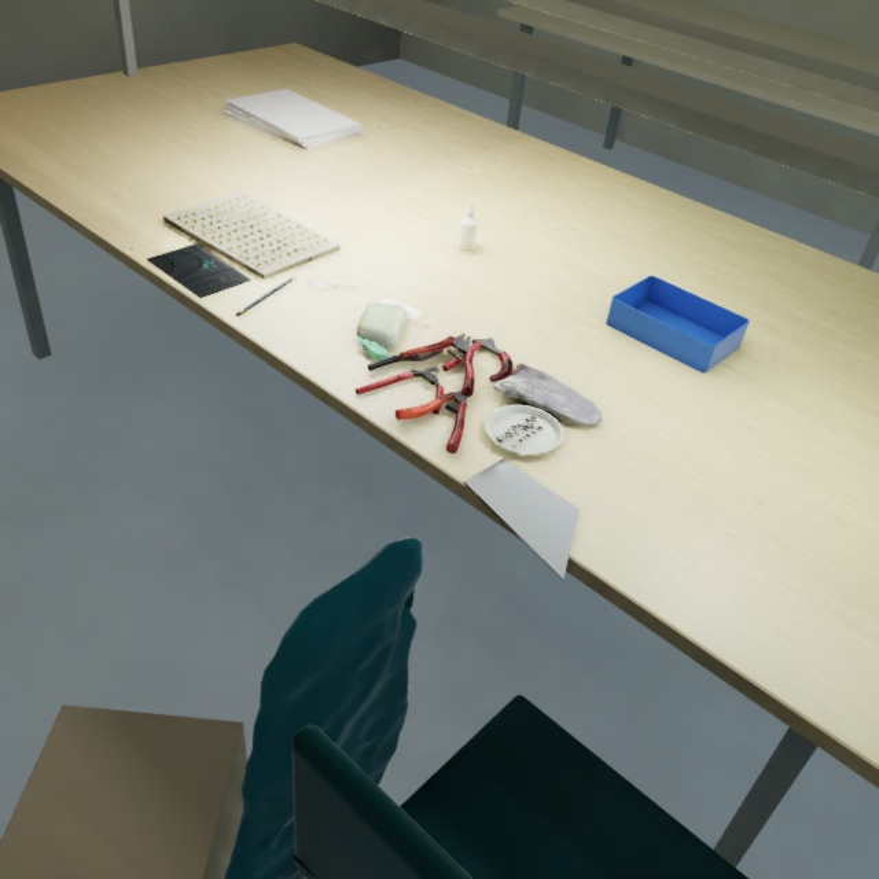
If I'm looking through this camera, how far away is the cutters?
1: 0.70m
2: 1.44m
2: 1.44m
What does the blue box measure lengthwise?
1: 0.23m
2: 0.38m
1: 0.23m
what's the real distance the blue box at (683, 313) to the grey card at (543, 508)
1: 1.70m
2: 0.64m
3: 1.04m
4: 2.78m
2: 0.64m
